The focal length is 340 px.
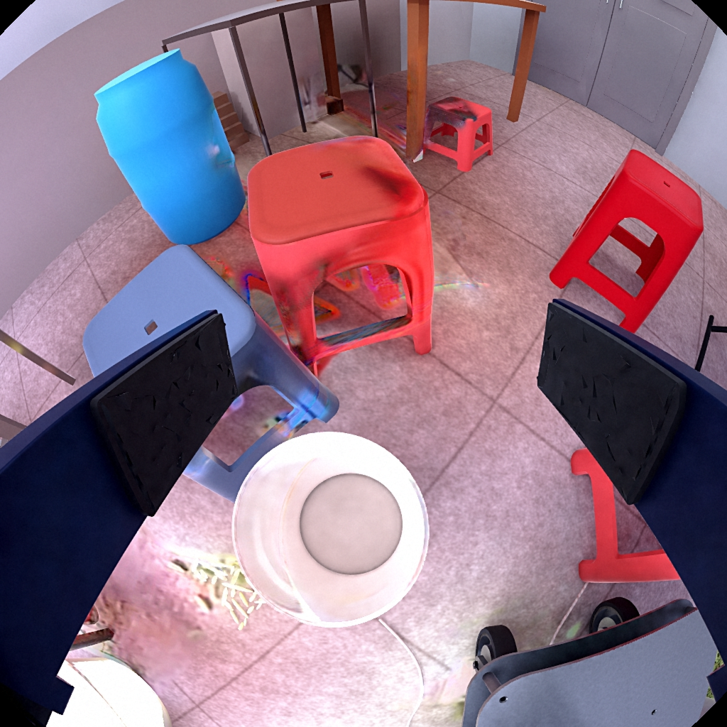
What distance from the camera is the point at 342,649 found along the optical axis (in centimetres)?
58.3

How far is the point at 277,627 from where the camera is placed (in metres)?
0.61

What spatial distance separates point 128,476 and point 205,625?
36.54 inches

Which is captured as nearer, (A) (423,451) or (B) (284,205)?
(B) (284,205)

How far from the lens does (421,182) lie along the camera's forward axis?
3.935 ft

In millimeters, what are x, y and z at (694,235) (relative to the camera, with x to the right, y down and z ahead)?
(820, -317, 502)

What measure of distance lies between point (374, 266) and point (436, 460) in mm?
606

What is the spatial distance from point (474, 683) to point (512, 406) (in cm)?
64.5

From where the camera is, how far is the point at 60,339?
3.360 ft

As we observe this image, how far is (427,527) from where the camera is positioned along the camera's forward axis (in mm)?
418

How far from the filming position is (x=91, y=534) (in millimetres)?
36

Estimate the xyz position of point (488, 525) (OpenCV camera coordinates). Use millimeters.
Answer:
(293, 377, 690)

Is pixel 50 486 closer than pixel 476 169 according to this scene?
Yes

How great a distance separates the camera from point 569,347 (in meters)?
0.07

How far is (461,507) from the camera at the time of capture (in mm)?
714

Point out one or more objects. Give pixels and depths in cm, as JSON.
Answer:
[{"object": "white bucket", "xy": [314, 496], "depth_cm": 74.2}, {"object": "red plastic stool", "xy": [290, 226], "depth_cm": 48.5}]

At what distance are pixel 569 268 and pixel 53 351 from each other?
1964 millimetres
